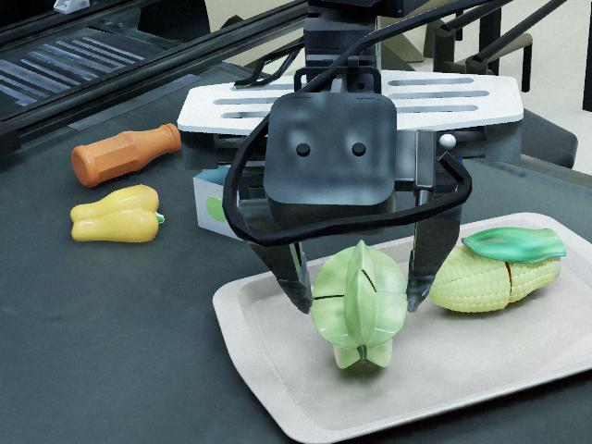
How far is the toy star fruit at (371,334) from me, looking through this camera?
A. 15 cm B. 34 cm C. 52 cm D. 23 cm
-> C. 52 cm
How far does the camera sit from the point at (374,23)?
A. 9 cm B. 44 cm C. 4 cm D. 20 cm
-> B. 44 cm
What's the straight distance from the point at (374,23) over to the point at (562,276)?
A. 24 cm B. 7 cm C. 16 cm D. 10 cm
-> A. 24 cm
The point at (523,231) and the point at (538,13): how much farther off is the second one?
A. 148 cm B. 31 cm C. 53 cm D. 88 cm
-> A. 148 cm
